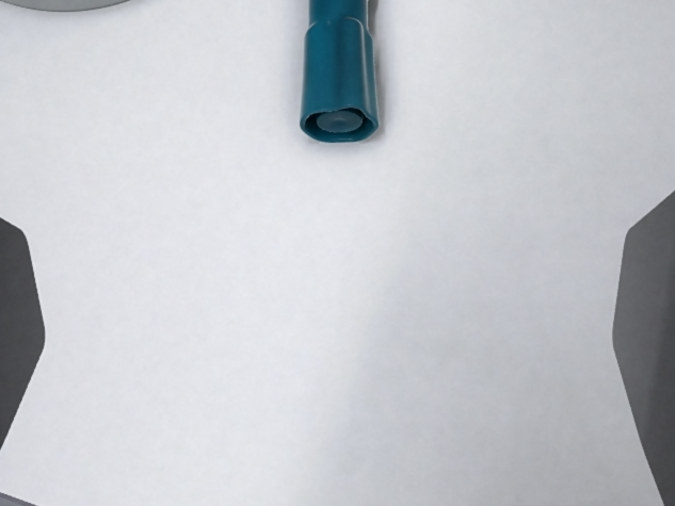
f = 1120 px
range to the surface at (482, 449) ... 23 centimeters.
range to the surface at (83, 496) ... 23 centimeters.
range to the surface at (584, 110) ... 26 centimeters.
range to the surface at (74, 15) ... 28 centimeters.
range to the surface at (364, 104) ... 24 centimeters.
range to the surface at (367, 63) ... 25 centimeters.
